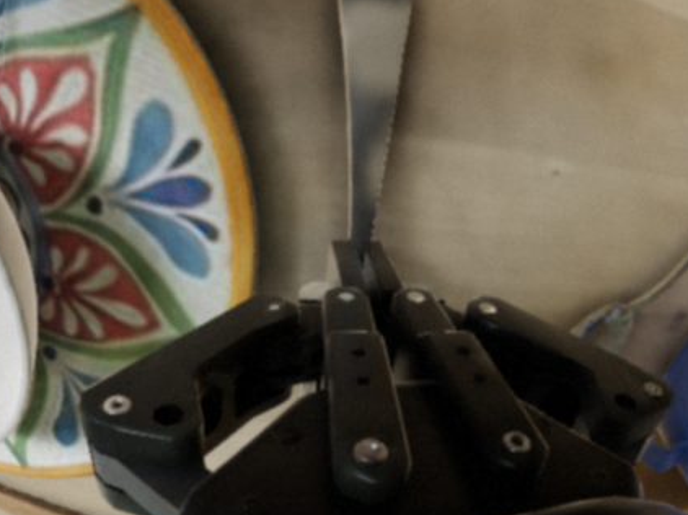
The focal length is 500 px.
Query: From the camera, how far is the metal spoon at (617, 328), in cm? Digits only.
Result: 21.4
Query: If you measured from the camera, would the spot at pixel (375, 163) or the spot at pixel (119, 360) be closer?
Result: spot at pixel (375, 163)
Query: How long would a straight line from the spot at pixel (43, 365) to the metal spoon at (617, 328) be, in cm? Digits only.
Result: 26.0
